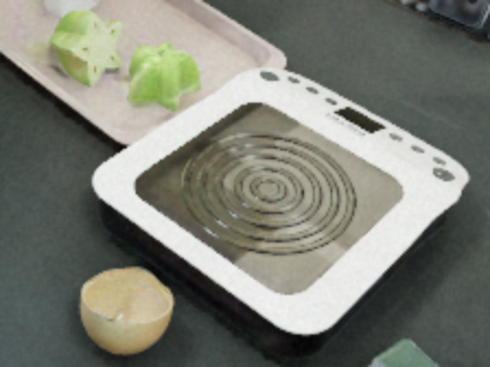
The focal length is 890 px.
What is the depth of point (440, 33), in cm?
67.5
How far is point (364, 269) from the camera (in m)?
0.442
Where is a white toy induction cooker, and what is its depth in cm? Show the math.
Location: (307, 219)
Endpoints: (175, 116), (391, 278)
Size in pixels = sqrt((391 - 175)**2 + (278 - 116)**2) = 270 px
Actual size ~ 15.5 cm
Distance = focal length * actual size / size in pixels = 890 * 15.5 / 270 = 51.1 cm
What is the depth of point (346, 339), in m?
0.450
